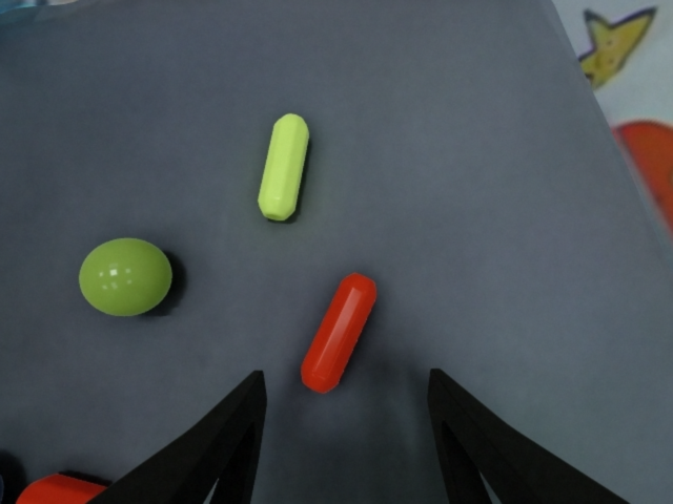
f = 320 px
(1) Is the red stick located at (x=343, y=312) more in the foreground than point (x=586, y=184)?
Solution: yes
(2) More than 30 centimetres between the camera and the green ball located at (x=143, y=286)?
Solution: no
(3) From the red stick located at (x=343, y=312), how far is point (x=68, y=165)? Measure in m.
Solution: My estimate is 0.172 metres.
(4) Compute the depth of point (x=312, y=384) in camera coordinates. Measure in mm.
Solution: About 139 millimetres.
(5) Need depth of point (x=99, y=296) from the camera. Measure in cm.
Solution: The depth is 13.2 centimetres.
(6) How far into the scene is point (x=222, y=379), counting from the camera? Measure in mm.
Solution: I'd estimate 155 millimetres.
